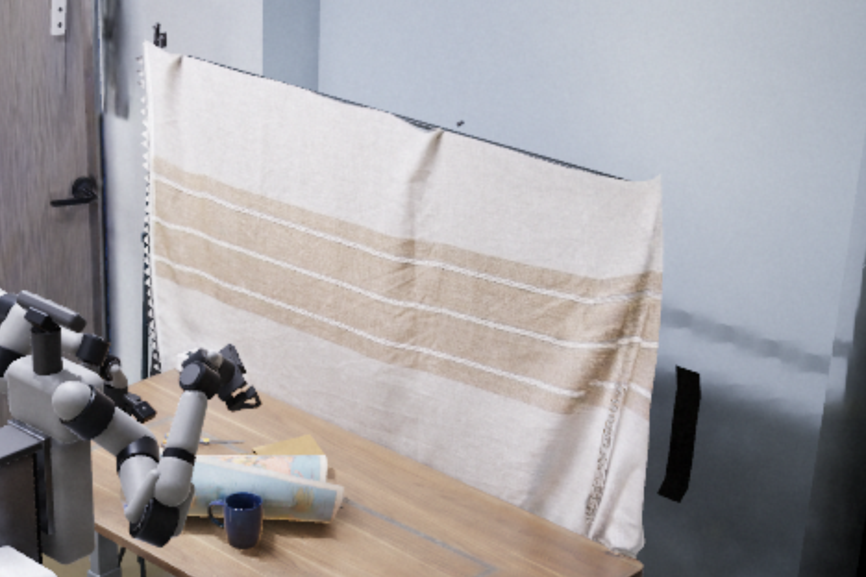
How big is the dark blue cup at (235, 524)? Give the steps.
Physical size ≈ 11.8 cm
Opposite edges: (235, 493), (235, 547)
Apparent size = 547 - 493 = 54 px
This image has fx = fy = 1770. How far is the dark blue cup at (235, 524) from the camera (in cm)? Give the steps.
Depth = focal length × physical size / apparent size = 1770 × 11.8 / 54 = 386.8 cm
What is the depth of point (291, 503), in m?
3.884
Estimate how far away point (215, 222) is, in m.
4.475
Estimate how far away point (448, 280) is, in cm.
402.2
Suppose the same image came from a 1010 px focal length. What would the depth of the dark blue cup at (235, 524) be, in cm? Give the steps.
Depth = focal length × physical size / apparent size = 1010 × 11.8 / 54 = 220.7 cm
